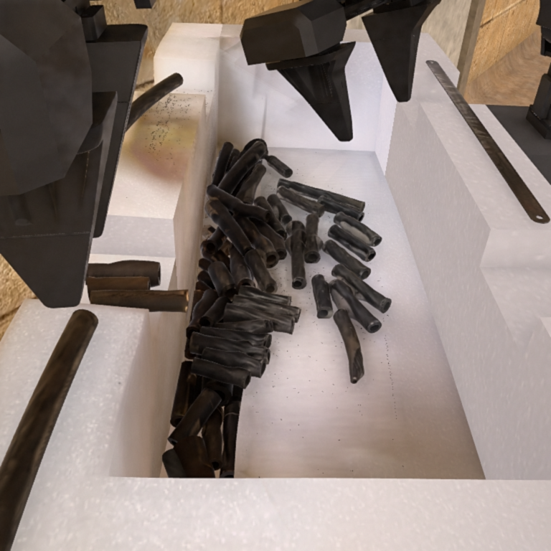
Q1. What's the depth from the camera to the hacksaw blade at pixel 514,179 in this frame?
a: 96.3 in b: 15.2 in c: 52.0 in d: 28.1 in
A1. b

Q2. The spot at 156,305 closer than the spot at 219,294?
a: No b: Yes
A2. b

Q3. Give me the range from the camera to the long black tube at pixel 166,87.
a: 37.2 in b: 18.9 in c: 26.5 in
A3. b

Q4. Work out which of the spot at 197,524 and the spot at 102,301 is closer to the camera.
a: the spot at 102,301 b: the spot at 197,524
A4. b

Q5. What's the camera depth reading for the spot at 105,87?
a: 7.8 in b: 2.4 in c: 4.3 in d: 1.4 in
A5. a

